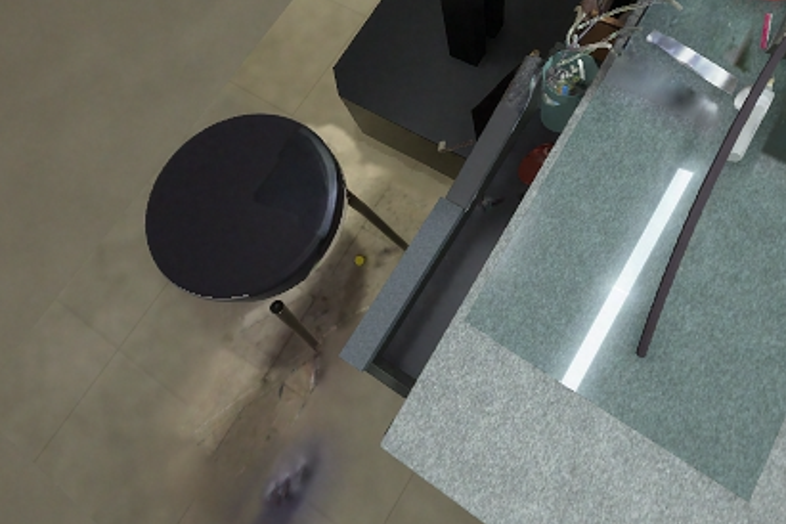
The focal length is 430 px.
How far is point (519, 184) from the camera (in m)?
0.631
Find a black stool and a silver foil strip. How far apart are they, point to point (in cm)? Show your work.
Black stool: at (285, 201), depth ≈ 77.9 cm
Silver foil strip: at (681, 56), depth ≈ 48.0 cm
Gap across the image ≈ 57.3 cm
Depth gap = 77.9 - 48.0 = 29.9 cm
Straight-line distance = √(gap across the image² + depth gap²) = √(57.3² + 29.9²) = 64.6 cm
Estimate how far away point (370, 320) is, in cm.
50.5
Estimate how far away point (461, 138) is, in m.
1.053
